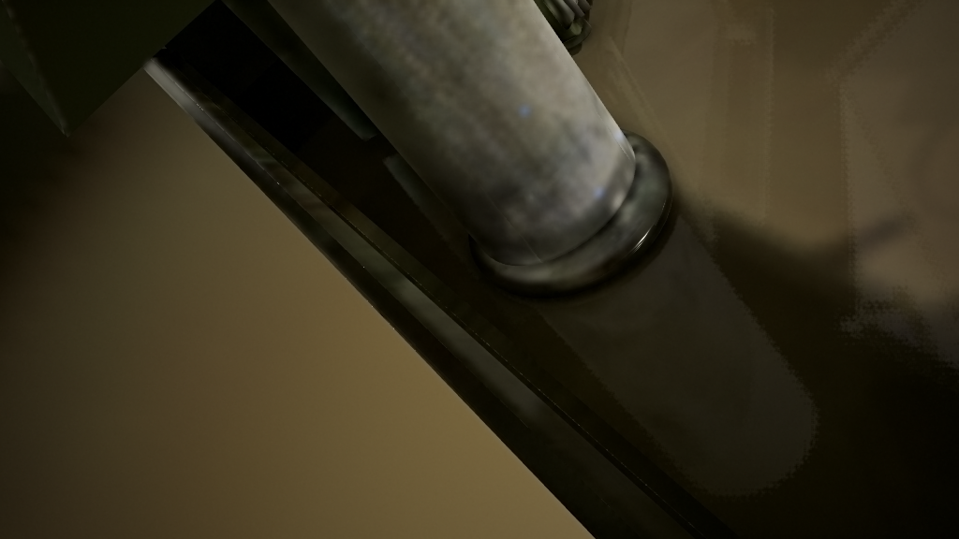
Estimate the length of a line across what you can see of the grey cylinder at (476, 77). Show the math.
Physical size: about 12.5 cm
Edge pixels: (395, 148), (545, 18)
Size in the image = sqrt((545 - 395)^2 + (148 - 18)^2) = 198 px
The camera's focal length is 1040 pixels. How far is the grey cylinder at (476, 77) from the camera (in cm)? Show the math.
Depth = focal length * physical size / size in the image = 1040 * 12.5 / 198 = 65.7 cm
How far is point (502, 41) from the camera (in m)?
0.62
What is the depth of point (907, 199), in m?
0.58
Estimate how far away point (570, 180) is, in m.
0.67
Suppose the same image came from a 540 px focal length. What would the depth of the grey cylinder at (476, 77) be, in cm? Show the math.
Depth = focal length * physical size / size in the image = 540 * 12.5 / 198 = 34.1 cm
